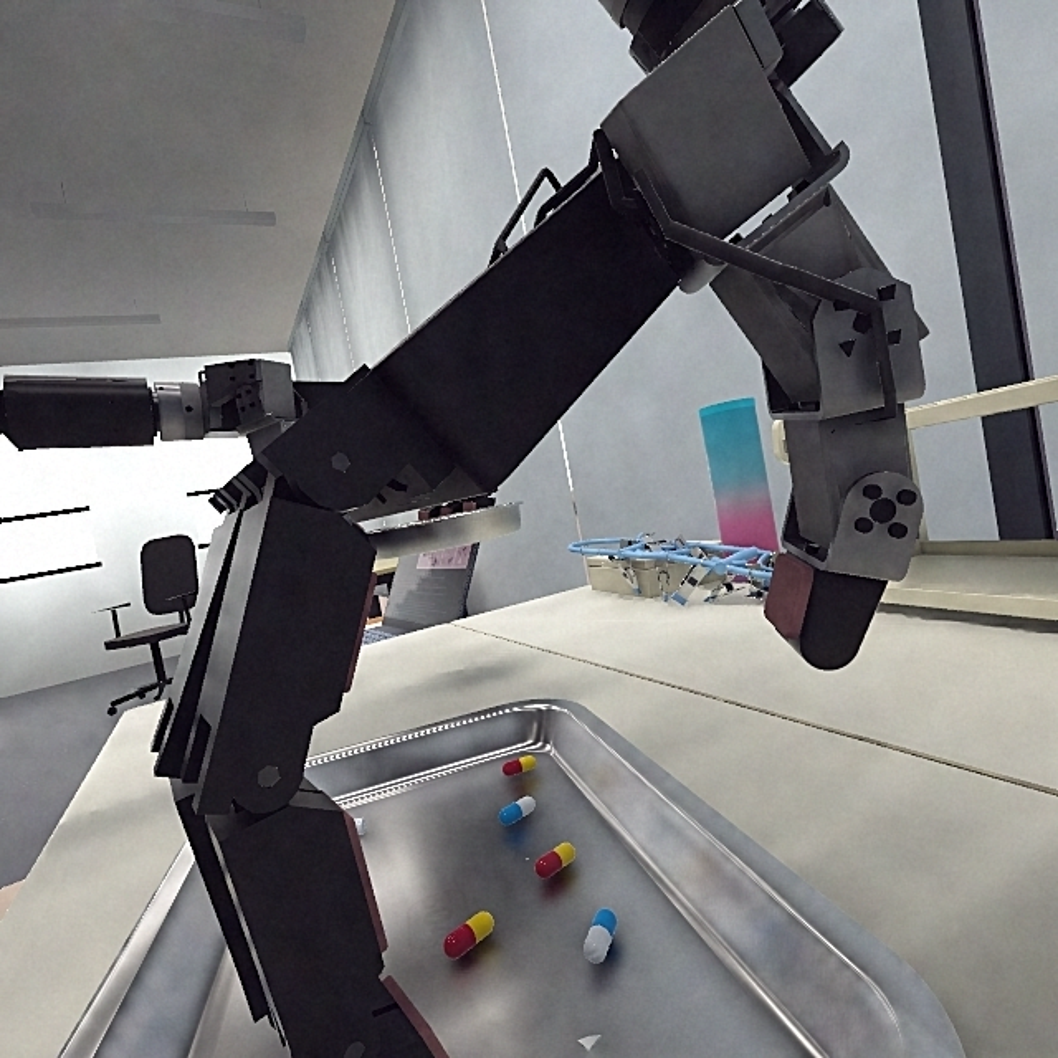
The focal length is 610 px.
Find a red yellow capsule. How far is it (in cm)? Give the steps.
Pixel: (458, 941)
Endpoints: (445, 952), (492, 916)
Size in the image = √((492 - 445)² + (952 - 916)²) = 59 px
Actual size ≈ 1.9 cm
Depth = focal length · actual size / size in the image = 610 · 1.9 / 59 = 19.6 cm
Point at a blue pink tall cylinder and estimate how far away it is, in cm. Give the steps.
Pixel: (738, 511)
Endpoints: (712, 487), (766, 478)
Size in the image = √((766 - 712)² + (487 - 478)²) = 55 px
Actual size ≈ 6.5 cm
Depth = focal length · actual size / size in the image = 610 · 6.5 / 55 = 72.1 cm
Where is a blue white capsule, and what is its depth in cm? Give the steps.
Pixel: (604, 928)
Endpoints: (590, 961), (610, 911)
Size in the image = √((610 - 590)² + (961 - 911)²) = 54 px
Actual size ≈ 1.7 cm
Depth = focal length · actual size / size in the image = 610 · 1.7 / 54 = 19.2 cm
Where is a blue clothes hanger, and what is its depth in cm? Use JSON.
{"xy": [696, 572], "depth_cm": 69.1}
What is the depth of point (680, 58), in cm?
13.6
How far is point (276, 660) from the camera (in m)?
0.12
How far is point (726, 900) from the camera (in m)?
0.20
